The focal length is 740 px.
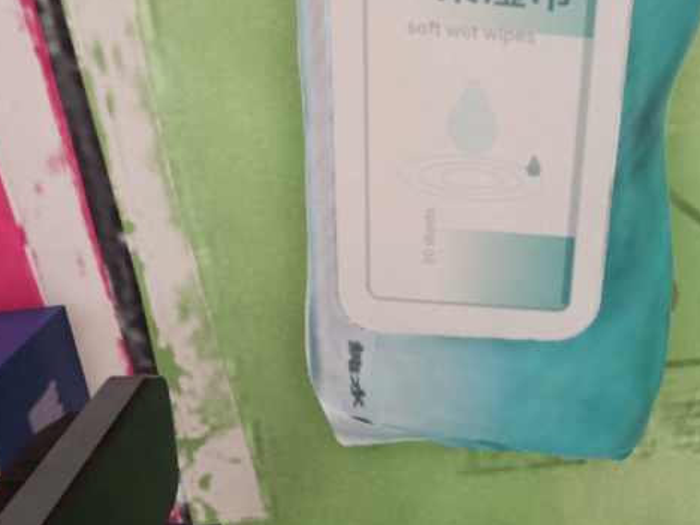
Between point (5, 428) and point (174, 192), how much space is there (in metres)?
0.08

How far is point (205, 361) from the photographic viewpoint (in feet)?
0.79

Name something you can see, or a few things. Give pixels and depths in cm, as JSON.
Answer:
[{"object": "teal wet wipes pack", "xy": [542, 329], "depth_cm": 18.3}]

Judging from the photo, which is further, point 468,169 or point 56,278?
point 56,278

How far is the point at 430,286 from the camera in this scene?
0.18 metres

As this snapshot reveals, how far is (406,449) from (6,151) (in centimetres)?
15.2

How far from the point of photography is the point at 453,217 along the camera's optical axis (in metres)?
0.17

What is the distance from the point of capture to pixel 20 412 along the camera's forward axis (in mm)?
209

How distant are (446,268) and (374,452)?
0.10m

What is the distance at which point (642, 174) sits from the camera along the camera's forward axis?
17.8cm

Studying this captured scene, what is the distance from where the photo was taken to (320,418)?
0.25 m

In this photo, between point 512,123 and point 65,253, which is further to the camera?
point 65,253

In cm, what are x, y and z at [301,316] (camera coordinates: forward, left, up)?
(23.4, 1.5, -1.7)

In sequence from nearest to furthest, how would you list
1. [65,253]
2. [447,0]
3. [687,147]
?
[447,0], [687,147], [65,253]

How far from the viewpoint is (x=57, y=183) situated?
0.22m

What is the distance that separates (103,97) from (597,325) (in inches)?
5.85

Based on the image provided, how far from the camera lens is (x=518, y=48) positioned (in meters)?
0.16

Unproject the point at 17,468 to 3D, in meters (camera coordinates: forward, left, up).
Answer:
(0.095, 0.040, -0.025)
